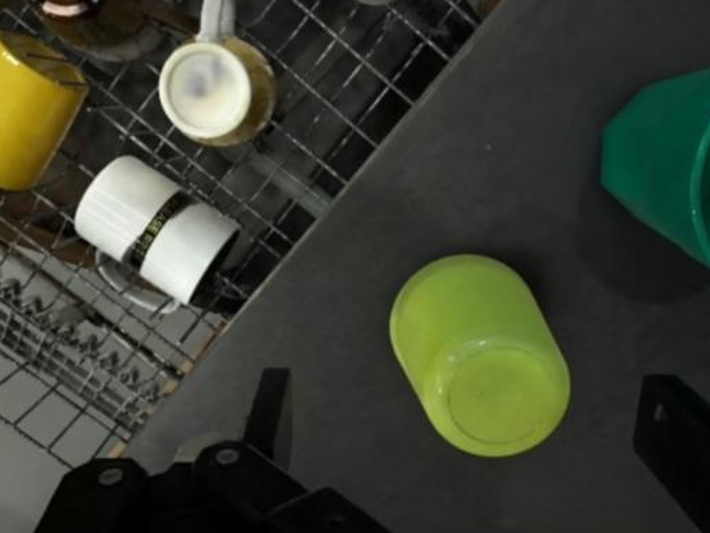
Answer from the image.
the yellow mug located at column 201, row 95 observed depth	43 centimetres
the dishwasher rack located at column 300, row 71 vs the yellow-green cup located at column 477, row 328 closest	the yellow-green cup
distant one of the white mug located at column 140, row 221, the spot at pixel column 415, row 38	the spot at pixel column 415, row 38
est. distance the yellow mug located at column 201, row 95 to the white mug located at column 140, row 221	12 centimetres
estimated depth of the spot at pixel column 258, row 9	72 centimetres
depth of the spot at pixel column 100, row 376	126 centimetres
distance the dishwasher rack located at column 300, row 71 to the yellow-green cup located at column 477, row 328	43 centimetres
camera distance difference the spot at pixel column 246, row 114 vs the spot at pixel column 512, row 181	13 centimetres
